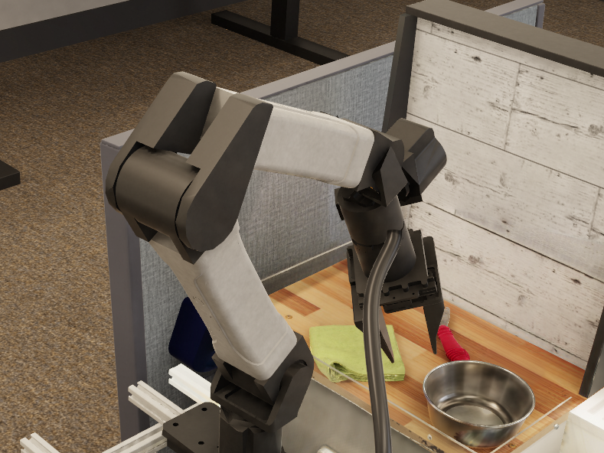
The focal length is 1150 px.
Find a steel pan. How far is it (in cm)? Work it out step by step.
Location: (490, 419)
Edge pixels: (428, 372), (520, 427)
Span in the image = sqrt((520 - 428)^2 + (427 - 372)^2) = 107 px
Real span: about 11.6 cm
Distance from the camera = focal length * real span / span in the image = 1150 * 11.6 / 107 = 124.7 cm
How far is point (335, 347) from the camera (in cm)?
135.1
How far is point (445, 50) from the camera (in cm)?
133.5
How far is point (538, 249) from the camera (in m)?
1.33
